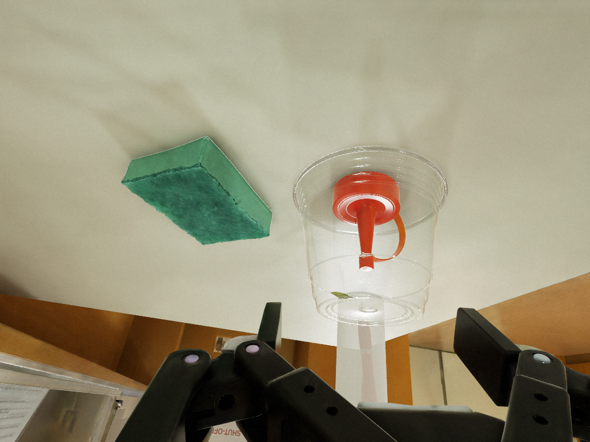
Length of the straight line joining the clear container at (346, 205) and the green sponge at (205, 205)? Roughly is fine.
Answer: 3 in
Pick the nearer of the clear container at (346, 205) and the green sponge at (205, 205).
Answer: the clear container
i need the depth for the spot at (483, 377)
Roughly is fine.
Answer: 5 in
Which has the lower depth value, the spot at (486, 58) or the spot at (124, 83)?
Answer: the spot at (486, 58)
